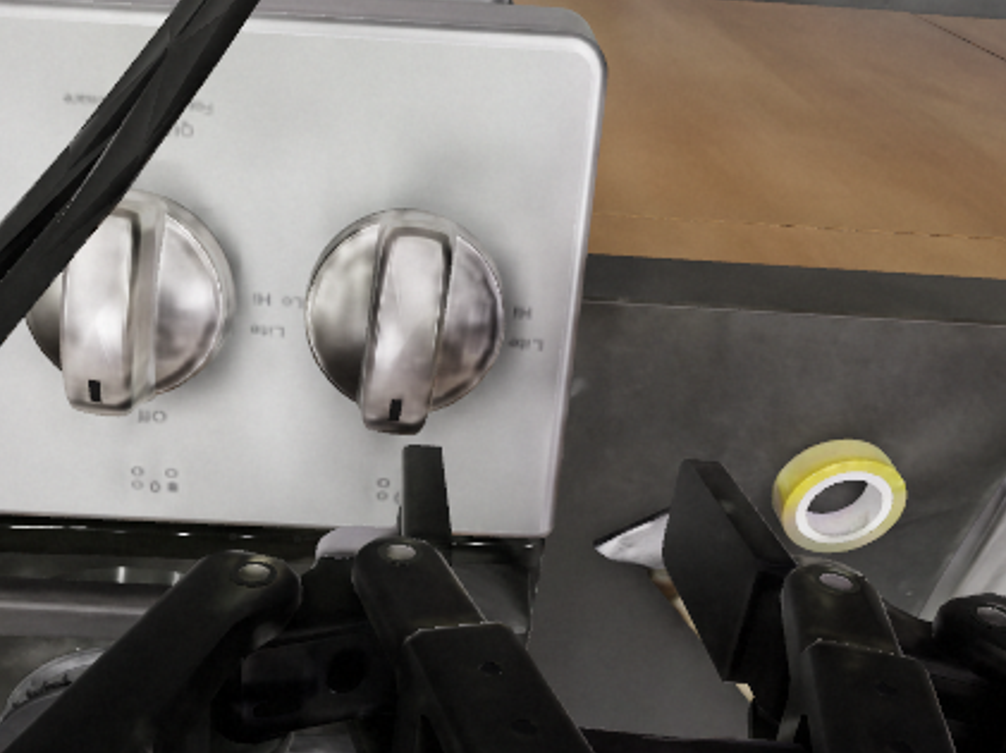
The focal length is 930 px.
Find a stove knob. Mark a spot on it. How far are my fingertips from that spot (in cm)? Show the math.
Where the fingertips would meet: at (553, 499), depth: about 17.0 cm
Stove knob: at (402, 285), depth: about 20.7 cm
Ahead = object depth - fingertip depth = 20.7 - 17.0 = 3.7 cm
Right of the fingertips: about -2.8 cm
Down from the fingertips: about -4.5 cm
Distance = sqrt(ahead^2 + right^2 + down^2) = sqrt(3.7^2 + (-2.8)^2 + (-4.5)^2) = 6.5 cm
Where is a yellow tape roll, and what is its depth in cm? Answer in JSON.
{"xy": [861, 531], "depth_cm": 35.8}
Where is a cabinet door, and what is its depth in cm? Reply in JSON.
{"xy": [787, 132], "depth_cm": 58.1}
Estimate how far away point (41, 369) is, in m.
0.249
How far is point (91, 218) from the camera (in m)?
0.095
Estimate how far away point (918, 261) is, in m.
0.429
